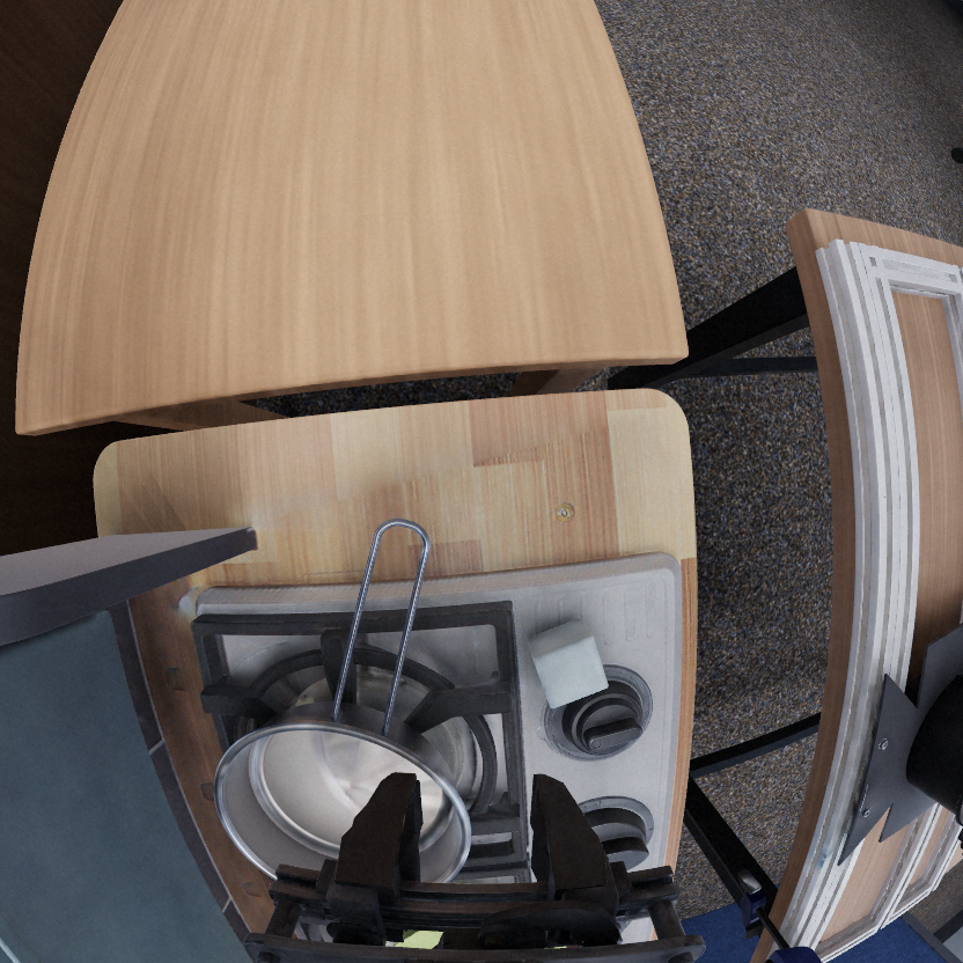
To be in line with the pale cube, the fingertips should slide 4 centimeters right.
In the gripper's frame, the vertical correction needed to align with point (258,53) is 38 centimeters up.
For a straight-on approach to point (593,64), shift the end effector 7 centimeters right and 35 centimeters up.
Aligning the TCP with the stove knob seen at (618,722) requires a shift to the right.
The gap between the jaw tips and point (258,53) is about 42 centimeters.
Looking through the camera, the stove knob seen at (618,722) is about 17 centimeters away.
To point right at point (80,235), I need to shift 26 centimeters left and 25 centimeters up.
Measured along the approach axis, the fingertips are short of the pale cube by 4 centimeters.
